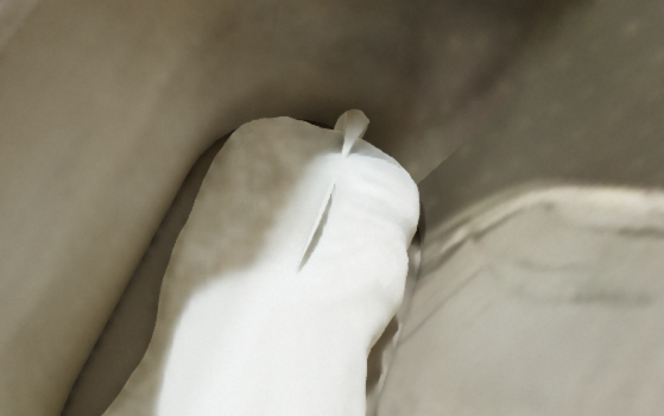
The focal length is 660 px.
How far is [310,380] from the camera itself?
0.468 meters

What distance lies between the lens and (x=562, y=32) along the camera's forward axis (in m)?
0.475

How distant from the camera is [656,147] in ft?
1.331

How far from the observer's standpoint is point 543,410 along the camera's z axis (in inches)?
15.14

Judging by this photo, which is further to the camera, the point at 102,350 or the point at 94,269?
the point at 102,350

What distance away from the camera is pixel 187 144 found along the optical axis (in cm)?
56.6

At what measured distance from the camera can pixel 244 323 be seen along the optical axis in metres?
0.466

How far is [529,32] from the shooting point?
0.496 metres

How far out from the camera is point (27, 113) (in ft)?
0.885

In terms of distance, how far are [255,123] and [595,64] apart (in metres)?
0.268

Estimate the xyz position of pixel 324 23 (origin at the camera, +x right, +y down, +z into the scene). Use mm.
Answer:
(-7, -156, 554)

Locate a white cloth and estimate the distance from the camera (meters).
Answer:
(263, 277), 0.485 meters

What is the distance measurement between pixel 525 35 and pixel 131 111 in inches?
11.47

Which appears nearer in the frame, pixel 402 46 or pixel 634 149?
pixel 634 149

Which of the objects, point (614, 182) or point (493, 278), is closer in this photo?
point (614, 182)

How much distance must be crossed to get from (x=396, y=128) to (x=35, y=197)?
39.7 cm

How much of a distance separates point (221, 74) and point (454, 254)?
252mm

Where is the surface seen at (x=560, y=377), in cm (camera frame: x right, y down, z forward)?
(12.2, 9.2, 38.6)
